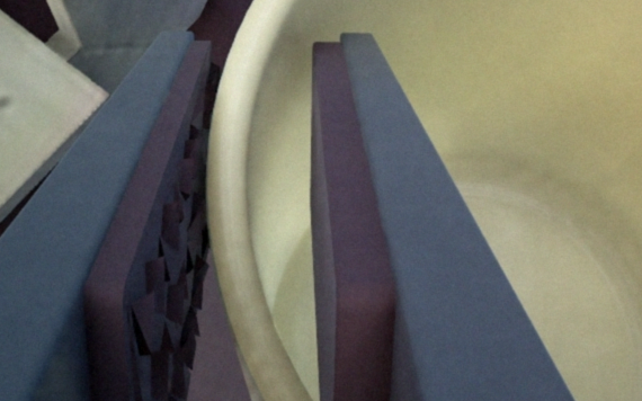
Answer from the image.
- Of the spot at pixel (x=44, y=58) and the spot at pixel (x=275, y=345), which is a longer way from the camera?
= spot at pixel (x=44, y=58)
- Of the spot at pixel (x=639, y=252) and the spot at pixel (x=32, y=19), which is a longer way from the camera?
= spot at pixel (x=32, y=19)
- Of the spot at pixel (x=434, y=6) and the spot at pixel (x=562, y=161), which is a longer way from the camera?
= spot at pixel (x=562, y=161)
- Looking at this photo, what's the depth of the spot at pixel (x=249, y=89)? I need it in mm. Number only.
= 77
